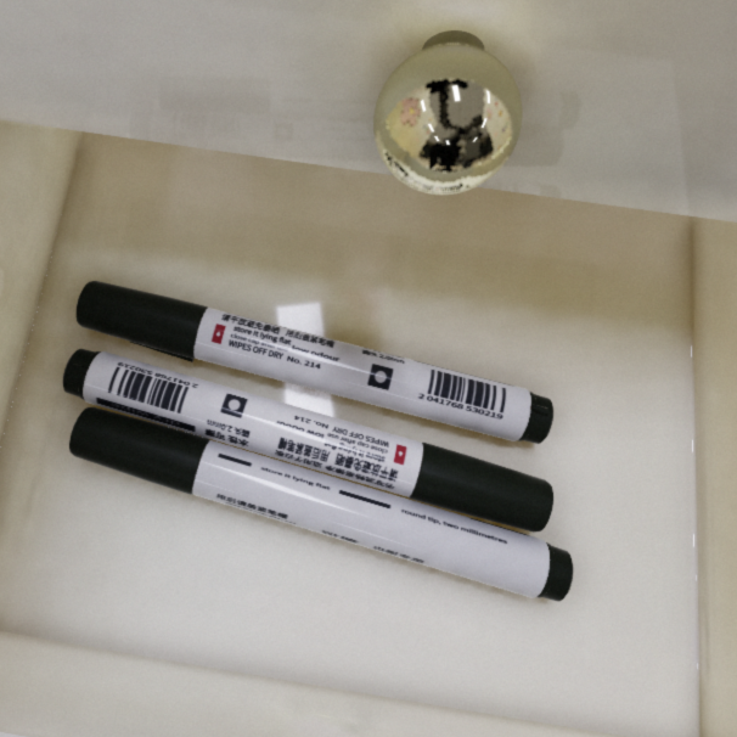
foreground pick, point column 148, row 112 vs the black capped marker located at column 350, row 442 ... point column 148, row 112
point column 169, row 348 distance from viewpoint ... 0.179 m
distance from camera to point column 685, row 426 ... 0.206 m
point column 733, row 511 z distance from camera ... 0.186 m
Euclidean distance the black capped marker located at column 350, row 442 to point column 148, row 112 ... 0.098 m
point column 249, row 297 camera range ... 0.196 m
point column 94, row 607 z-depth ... 0.173 m
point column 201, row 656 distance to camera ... 0.175 m
